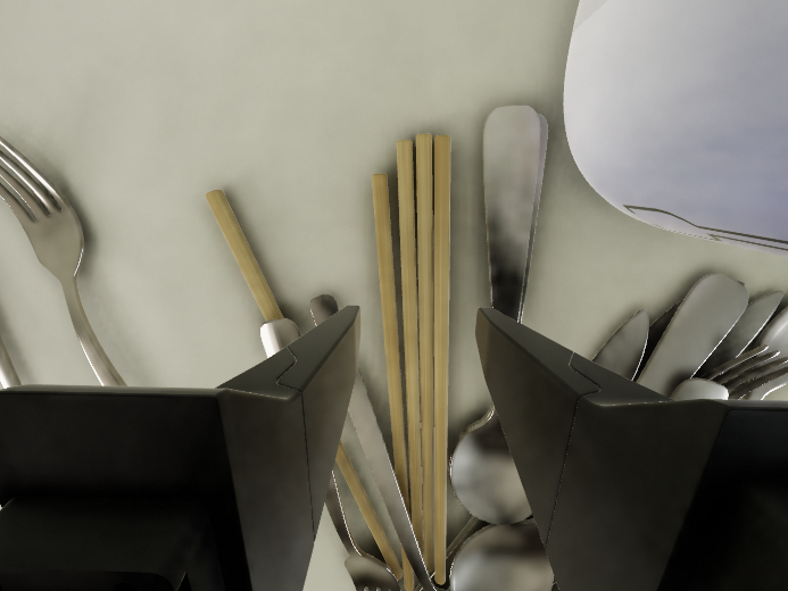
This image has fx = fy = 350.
Q: do i go right to grab the chopstick at (253, 267)? True or false?
A: false
Q: do i go right to grab the silver utensil at (359, 568)? True or false?
A: false
Q: do i go right to grab point (329, 38)? True or false?
A: false
Q: do i go right to grab point (649, 304)? True or false?
A: true
Q: How far is point (414, 321) beyond where the jaws currently end, along the gripper axis? Give it in cm. Digits only.
A: 2.5
